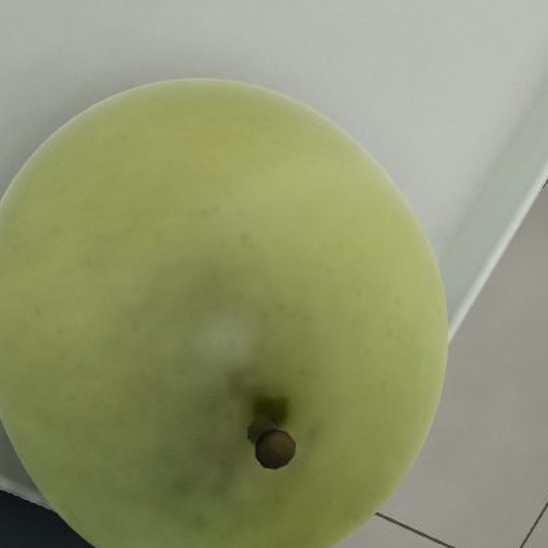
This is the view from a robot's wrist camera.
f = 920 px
farther from viewpoint the point at 481,134 vs the pale green pear at 167,330: the point at 481,134
camera range to the point at 359,397: 0.12 m
depth to the point at 373,140: 0.19 m
less depth (the point at 467,14 vs the point at 300,169): the point at 300,169
farthest of the point at 210,213 and the point at 108,58: the point at 108,58
